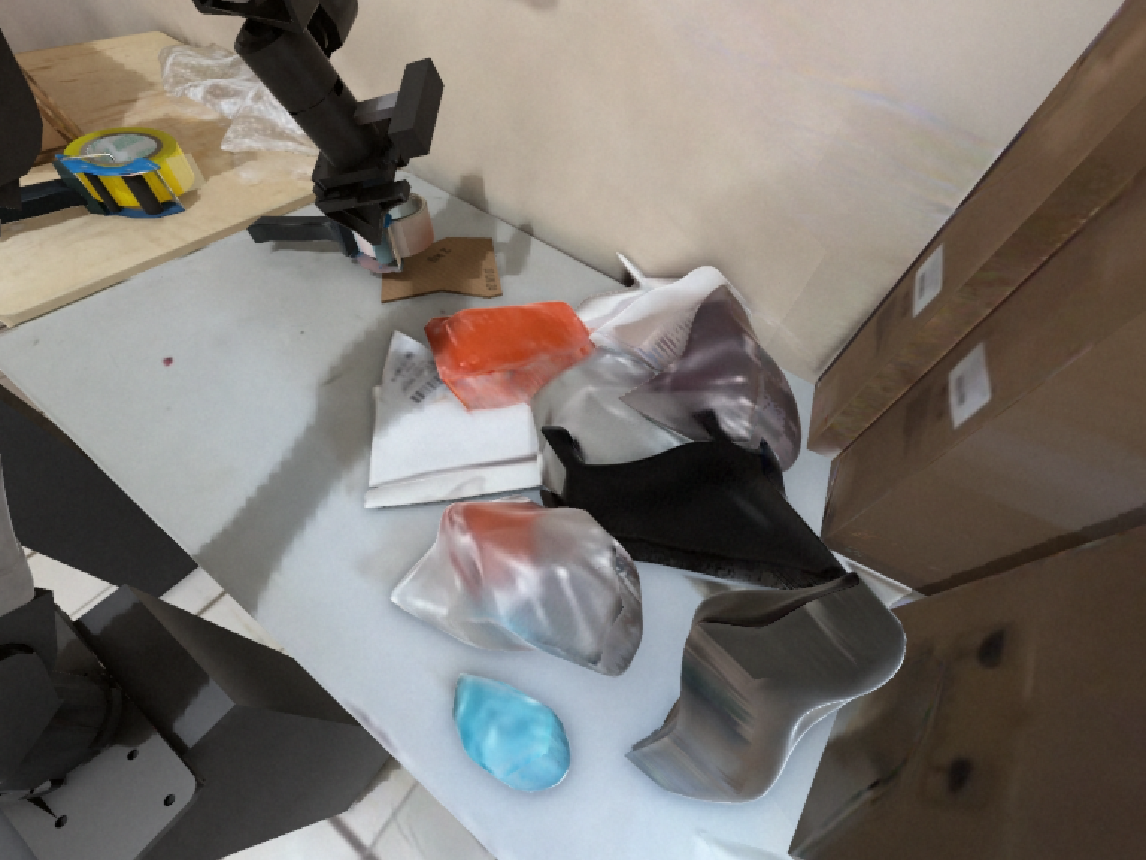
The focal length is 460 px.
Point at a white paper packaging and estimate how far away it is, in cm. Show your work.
Position in the image: (417, 469)
Endpoints: (373, 419), (530, 407)
Apparent span = sqrt((530 - 373)^2 + (419 - 407)^2) = 157 px
Physical span: about 16.5 cm
Distance = focal length * physical span / apparent span = 460 * 16.5 / 157 = 48.3 cm
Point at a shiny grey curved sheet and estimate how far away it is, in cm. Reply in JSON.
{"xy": [824, 644], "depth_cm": 28.0}
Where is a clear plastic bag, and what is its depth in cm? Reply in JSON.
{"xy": [591, 590], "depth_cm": 33.4}
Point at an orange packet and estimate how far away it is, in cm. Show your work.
Position in the image: (478, 338)
Endpoints: (435, 363), (593, 349)
Apparent span = sqrt((593 - 435)^2 + (363 - 349)^2) = 159 px
Physical span: about 17.4 cm
Distance = focal length * physical span / apparent span = 460 * 17.4 / 159 = 50.3 cm
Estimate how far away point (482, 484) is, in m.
0.44
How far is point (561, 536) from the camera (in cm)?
35.7
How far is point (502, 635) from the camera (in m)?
0.35
